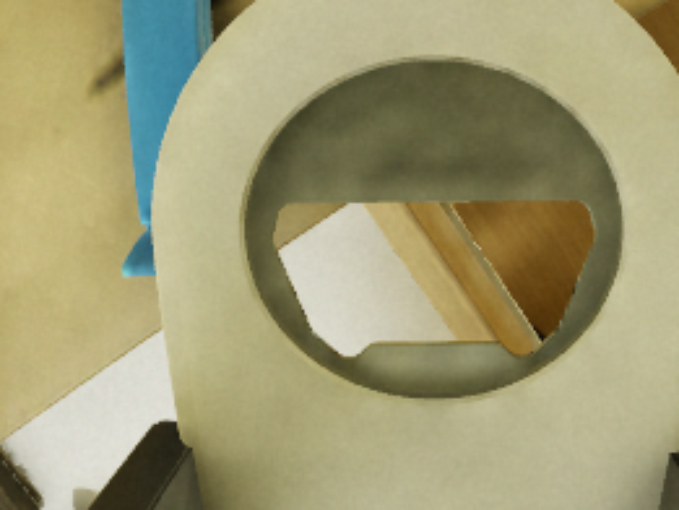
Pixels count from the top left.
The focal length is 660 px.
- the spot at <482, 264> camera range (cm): 30.0
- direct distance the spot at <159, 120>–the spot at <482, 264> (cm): 22.3
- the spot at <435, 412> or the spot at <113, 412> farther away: spot at <113, 412>
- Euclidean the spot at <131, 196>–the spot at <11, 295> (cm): 3.6
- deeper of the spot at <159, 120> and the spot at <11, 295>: spot at <11, 295>
